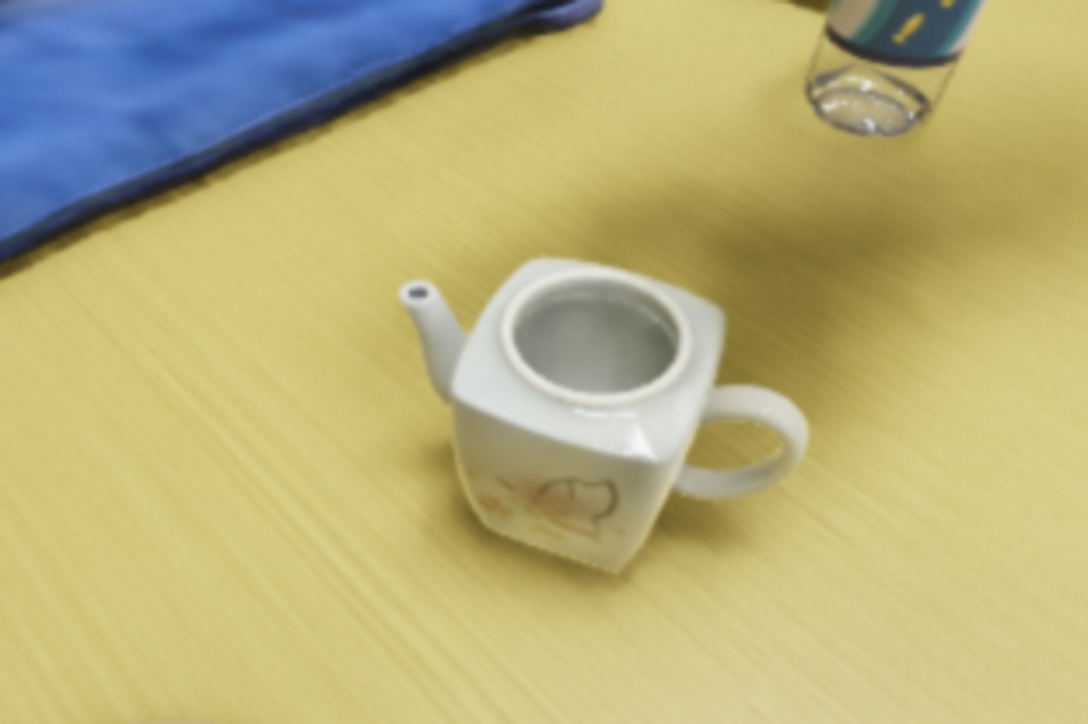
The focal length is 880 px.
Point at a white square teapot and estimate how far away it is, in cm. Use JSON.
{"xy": [540, 382], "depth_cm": 20.1}
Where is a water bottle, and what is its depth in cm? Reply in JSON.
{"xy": [904, 61], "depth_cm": 37.6}
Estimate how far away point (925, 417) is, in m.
0.295
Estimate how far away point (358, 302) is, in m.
0.325
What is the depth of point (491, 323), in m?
0.219
